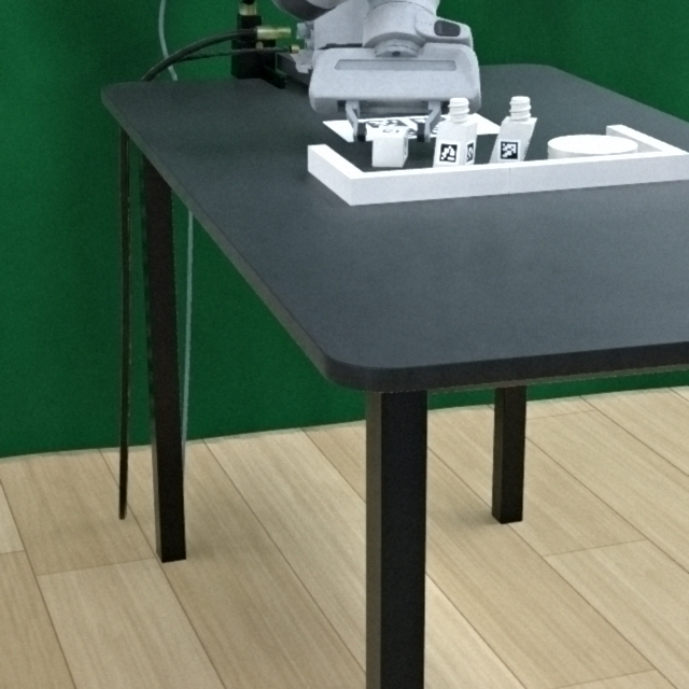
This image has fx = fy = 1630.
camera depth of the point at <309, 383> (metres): 3.04
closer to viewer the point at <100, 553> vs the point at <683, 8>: point at <100, 553>
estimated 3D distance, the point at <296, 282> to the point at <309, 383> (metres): 1.61
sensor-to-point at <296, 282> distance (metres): 1.43
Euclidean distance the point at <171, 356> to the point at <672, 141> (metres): 0.84
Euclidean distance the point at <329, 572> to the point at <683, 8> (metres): 1.27
